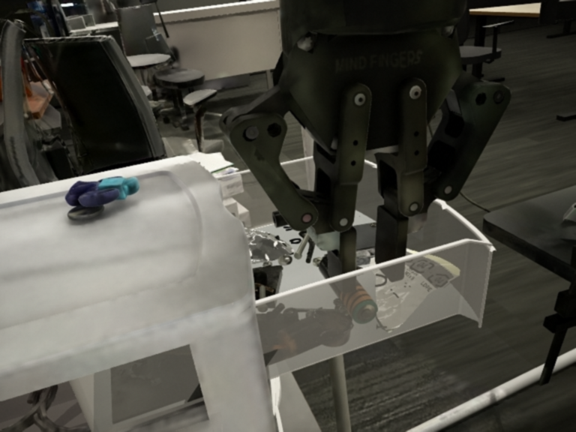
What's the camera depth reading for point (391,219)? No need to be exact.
23 cm.
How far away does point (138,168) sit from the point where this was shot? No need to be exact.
30 cm.
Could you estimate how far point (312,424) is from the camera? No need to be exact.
32 cm.
